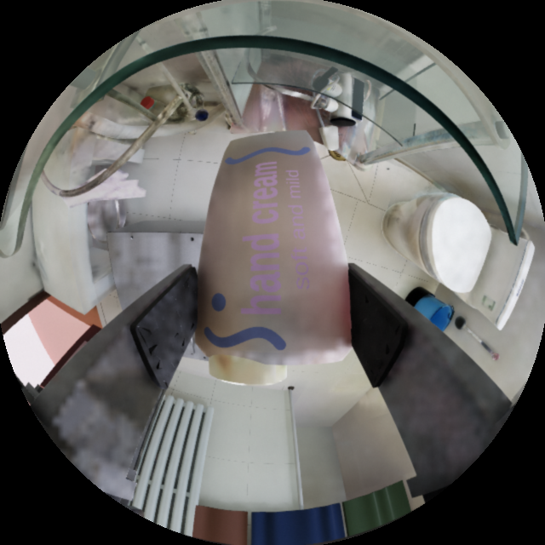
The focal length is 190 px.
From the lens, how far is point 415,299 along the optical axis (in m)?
0.969

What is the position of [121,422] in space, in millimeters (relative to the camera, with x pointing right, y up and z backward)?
(-33, -33, -23)

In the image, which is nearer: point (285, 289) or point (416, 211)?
point (285, 289)

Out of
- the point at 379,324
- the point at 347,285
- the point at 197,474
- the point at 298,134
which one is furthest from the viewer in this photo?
the point at 197,474

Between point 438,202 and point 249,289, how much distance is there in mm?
697

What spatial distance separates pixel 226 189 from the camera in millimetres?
84

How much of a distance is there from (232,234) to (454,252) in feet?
2.503

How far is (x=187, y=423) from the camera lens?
852 mm

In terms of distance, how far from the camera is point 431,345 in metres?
0.027

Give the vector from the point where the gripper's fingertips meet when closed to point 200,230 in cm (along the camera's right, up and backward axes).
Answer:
(-23.8, 14.9, -51.5)

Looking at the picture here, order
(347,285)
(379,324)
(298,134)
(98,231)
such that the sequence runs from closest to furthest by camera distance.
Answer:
(379,324)
(347,285)
(298,134)
(98,231)

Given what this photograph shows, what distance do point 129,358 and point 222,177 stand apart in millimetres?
90

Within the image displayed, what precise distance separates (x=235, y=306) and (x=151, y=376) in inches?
1.46

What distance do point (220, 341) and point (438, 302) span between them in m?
1.247

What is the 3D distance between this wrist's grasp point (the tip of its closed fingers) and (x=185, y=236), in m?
0.564

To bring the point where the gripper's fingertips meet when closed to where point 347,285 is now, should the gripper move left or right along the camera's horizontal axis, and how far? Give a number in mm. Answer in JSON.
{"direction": "right", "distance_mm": 29}

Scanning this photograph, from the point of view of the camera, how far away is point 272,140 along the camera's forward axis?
0.092 metres

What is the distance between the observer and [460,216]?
1.357 ft

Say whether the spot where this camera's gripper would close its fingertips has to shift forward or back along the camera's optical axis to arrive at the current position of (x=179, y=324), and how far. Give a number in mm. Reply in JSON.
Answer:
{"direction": "back", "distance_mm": 23}

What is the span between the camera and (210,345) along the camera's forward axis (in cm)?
6.8

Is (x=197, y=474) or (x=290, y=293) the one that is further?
(x=197, y=474)

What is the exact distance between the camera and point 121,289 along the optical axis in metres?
0.625

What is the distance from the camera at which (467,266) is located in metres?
0.479

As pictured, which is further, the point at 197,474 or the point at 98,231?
the point at 98,231

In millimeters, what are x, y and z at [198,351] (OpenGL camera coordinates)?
(-323, -346, -747)

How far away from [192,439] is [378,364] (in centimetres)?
130.4

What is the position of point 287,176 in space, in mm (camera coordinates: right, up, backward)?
(7, 43, -77)
